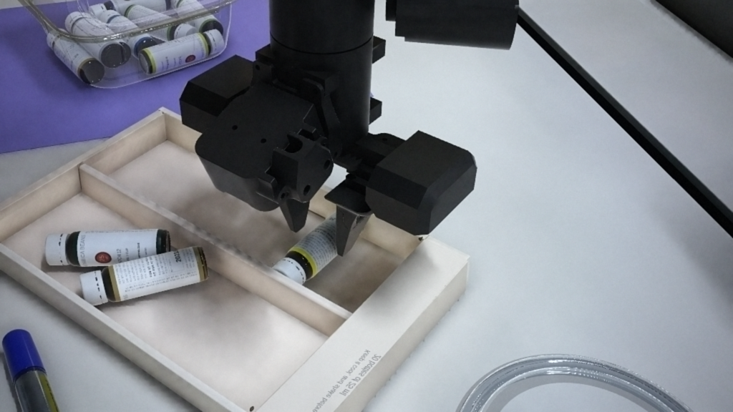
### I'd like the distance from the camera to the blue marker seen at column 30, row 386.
44.7 centimetres

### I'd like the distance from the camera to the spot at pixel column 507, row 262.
56.4 centimetres

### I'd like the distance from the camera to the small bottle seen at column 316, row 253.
53.0 centimetres

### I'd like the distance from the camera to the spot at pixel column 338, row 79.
43.4 centimetres

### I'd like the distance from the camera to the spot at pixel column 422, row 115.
70.3 centimetres

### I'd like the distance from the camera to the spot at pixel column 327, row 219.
55.4 centimetres

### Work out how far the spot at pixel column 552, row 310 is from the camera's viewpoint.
53.0 centimetres

